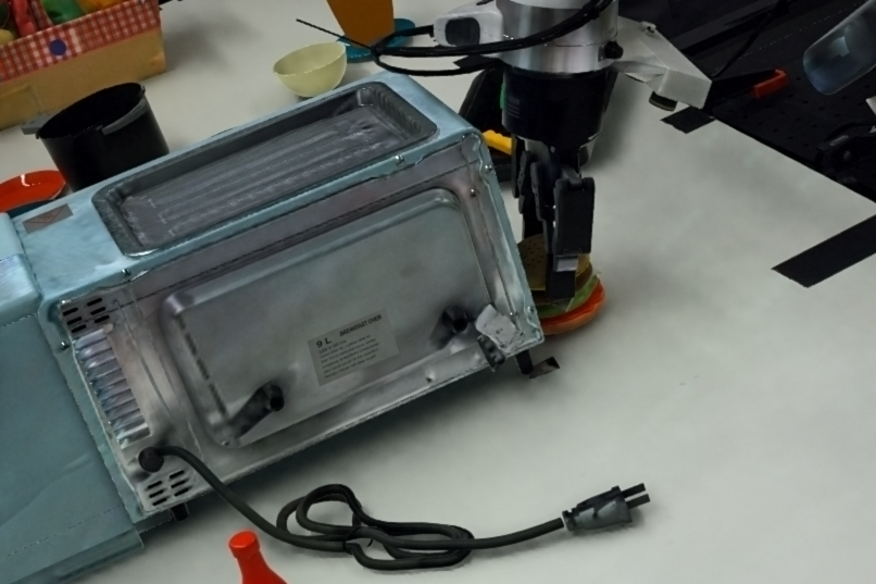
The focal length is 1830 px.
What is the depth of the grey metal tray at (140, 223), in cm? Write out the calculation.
Real size ≈ 23.0 cm
Edges: (107, 228), (409, 103)
Size in pixels = √((409 − 107)² + (228 − 103)²) = 327 px
Distance = focal length × real size ÷ size in pixels = 1830 × 23.0 ÷ 327 = 128.7 cm
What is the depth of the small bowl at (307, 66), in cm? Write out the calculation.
Real size ≈ 7.5 cm
Edges: (278, 79), (346, 62)
Size in pixels = √((346 − 278)² + (79 − 62)²) = 70 px
Distance = focal length × real size ÷ size in pixels = 1830 × 7.5 ÷ 70 = 196.1 cm
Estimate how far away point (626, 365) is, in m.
1.338
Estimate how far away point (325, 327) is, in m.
1.250
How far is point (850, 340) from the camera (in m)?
1.290
